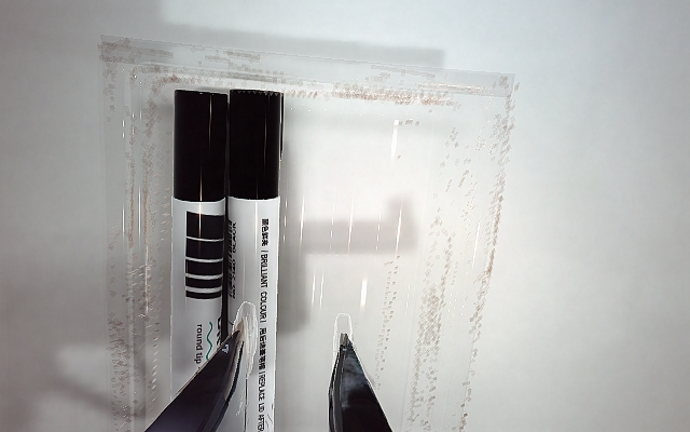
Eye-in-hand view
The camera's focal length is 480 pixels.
<question>Depth estimate for the whiteboard marker at x=199, y=304, please.</question>
<answer>The whiteboard marker at x=199, y=304 sits about 14.6 cm away.</answer>
<question>If you measured straight from point x=279, y=140 to the whiteboard marker at x=199, y=304 with a ruler, what would you get?</question>
<answer>That's roughly 5.5 cm.</answer>
<question>How far is point x=166, y=423 from me, looking through this camera?</question>
<answer>The depth is 7.9 cm.</answer>
<question>What is the depth value of point x=232, y=178?</question>
<answer>The depth is 14.1 cm.</answer>
<question>From point x=263, y=362, how far is point x=189, y=332?</question>
<answer>Straight line: 2.5 cm.</answer>
